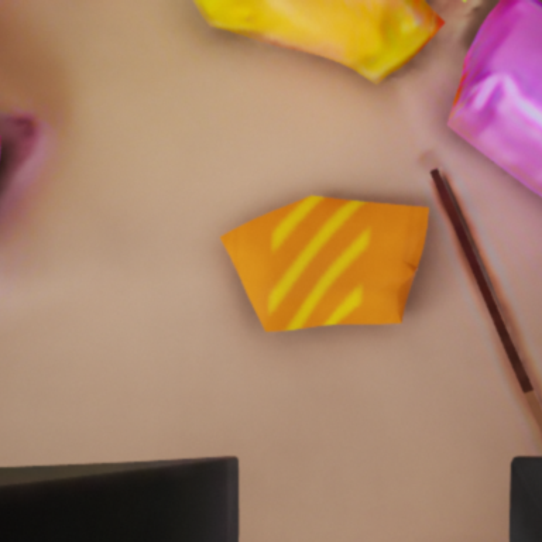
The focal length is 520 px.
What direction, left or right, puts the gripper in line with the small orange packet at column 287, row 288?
Left.
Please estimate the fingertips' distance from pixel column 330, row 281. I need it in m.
Around 0.060 metres.
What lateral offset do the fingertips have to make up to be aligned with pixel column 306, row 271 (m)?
0.008 metres left.
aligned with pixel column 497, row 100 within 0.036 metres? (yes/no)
No.
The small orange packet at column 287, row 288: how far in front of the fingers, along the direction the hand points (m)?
Around 0.050 metres.
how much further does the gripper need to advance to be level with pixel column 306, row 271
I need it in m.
Around 0.051 metres.
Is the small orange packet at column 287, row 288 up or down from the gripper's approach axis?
Up.
